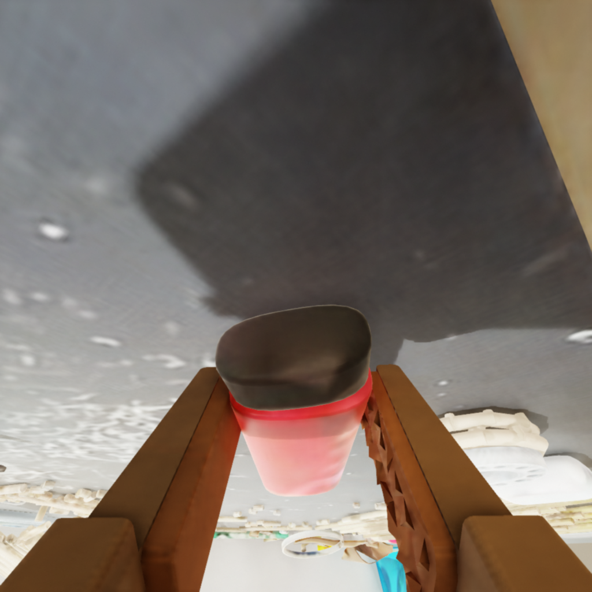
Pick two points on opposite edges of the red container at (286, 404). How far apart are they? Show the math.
True size ≈ 2.3 cm
Opposite edges: (234, 413), (371, 390)
Size in the image = sqrt((371 - 234)^2 + (413 - 390)^2) = 139 px
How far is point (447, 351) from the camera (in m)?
0.093
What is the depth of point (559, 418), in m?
0.134
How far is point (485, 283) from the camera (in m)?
0.072
